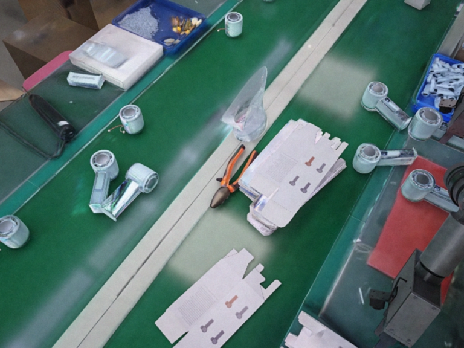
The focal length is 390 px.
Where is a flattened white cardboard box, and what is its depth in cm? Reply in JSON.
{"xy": [214, 304], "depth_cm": 81.4}
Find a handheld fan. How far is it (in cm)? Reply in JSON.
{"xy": [432, 119], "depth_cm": 88.9}
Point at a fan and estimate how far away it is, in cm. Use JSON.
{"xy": [113, 207], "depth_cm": 89.3}
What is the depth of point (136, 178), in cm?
92.8
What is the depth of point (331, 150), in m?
0.948
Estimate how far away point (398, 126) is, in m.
1.063
